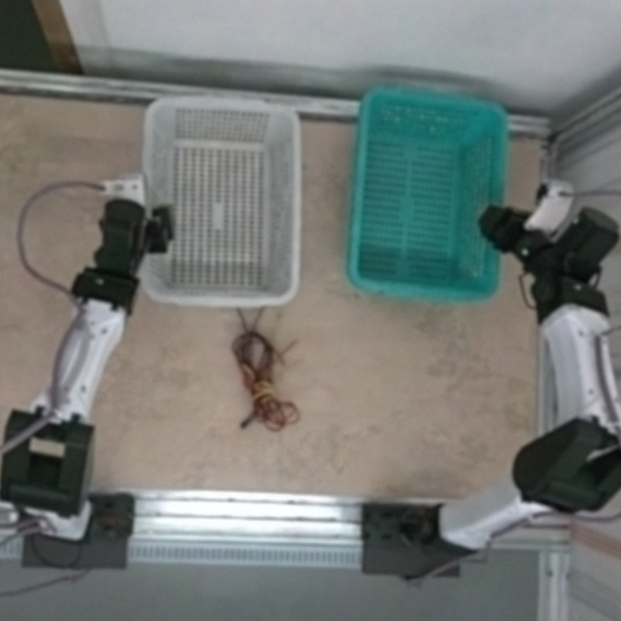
Compared with pixel column 300, row 292, is the white plastic basket seen at column 159, row 289 farther from the camera? No
Quick check: how far is the teal plastic basket seen at column 488, row 283 from the white plastic basket seen at column 159, row 289? Answer in cm. Roughly is fine. Digits only. 57
Could you tell me how far apart pixel column 193, row 450 and pixel column 287, row 452 really are? Answer in cm. Roughly is fine. Digits only. 17
Please report the distance between the lens and the teal plastic basket seen at column 488, row 283. Answer in cm. Roughly is fine. Digits only. 103
Tell me the distance between pixel column 50, row 360 and pixel column 572, row 541. Answer in cm. Roughly is fine. Digits only. 104
Give the 3D distance separating pixel column 300, row 292 and pixel column 241, row 146. Answer in cm. Roughly is fine. Digits only. 30
Give the depth of pixel column 319, row 528 relative to the camera. Answer in cm. Roughly is fine. Digits only. 102
